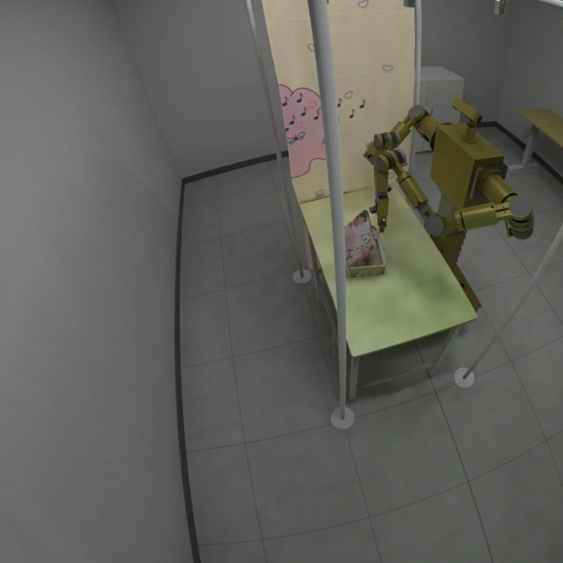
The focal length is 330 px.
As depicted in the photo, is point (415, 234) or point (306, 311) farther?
point (306, 311)

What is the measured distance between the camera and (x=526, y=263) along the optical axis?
2.235m

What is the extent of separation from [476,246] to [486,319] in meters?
0.709

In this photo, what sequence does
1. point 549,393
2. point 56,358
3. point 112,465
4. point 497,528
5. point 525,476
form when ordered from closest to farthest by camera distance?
1. point 56,358
2. point 112,465
3. point 497,528
4. point 525,476
5. point 549,393

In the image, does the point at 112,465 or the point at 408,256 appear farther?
the point at 408,256

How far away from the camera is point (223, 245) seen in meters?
2.889

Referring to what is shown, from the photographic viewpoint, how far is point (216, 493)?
5.428 feet

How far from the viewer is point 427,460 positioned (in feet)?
5.168

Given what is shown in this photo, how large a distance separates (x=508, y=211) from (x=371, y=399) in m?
1.344

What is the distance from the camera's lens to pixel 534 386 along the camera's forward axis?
166.2 centimetres

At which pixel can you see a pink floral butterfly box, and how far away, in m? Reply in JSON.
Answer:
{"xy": [367, 236], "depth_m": 1.417}

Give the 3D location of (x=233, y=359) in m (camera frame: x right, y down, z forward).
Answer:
(-0.327, 0.525, 2.199)

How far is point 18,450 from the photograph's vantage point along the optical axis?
66.7 cm

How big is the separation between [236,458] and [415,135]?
2168 millimetres

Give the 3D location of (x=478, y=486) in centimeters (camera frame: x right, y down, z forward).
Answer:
(110.8, 115.8, 140.5)

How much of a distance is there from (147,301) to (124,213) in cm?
57.3

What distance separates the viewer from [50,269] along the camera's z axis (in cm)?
108.2

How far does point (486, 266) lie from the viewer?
2.292 metres
